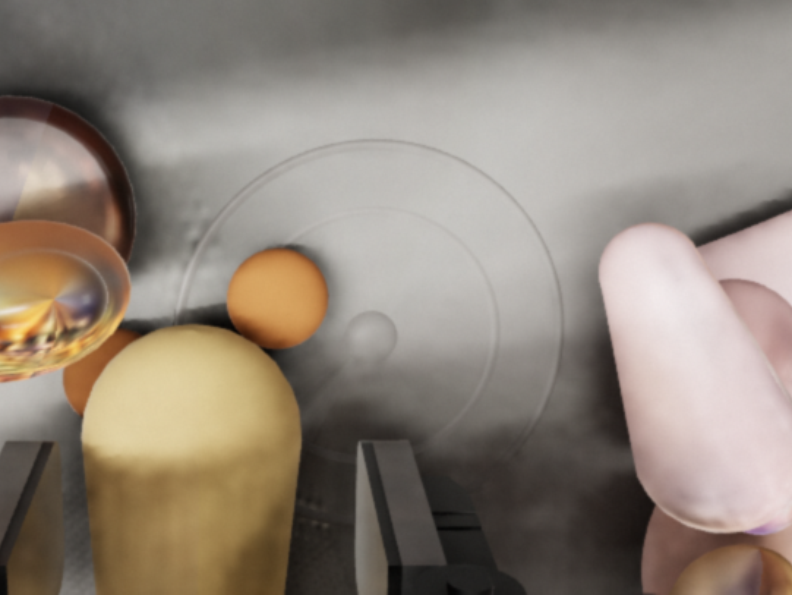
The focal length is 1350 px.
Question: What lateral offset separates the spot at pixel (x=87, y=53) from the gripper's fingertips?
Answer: I need to move sideways to line up with the spot at pixel (x=87, y=53), and the move is 1.8 centimetres to the left.

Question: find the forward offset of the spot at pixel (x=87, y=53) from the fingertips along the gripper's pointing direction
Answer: The spot at pixel (x=87, y=53) lies ahead of the gripper tips, along the gripper axis, by 2.8 centimetres.

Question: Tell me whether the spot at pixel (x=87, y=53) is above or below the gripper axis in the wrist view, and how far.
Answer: In the eye-in-hand camera, the up/down gap between the gripper's aim and the spot at pixel (x=87, y=53) is 6.0 centimetres up.

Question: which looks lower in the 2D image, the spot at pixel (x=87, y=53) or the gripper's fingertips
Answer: The gripper's fingertips are lower in the 2D image.

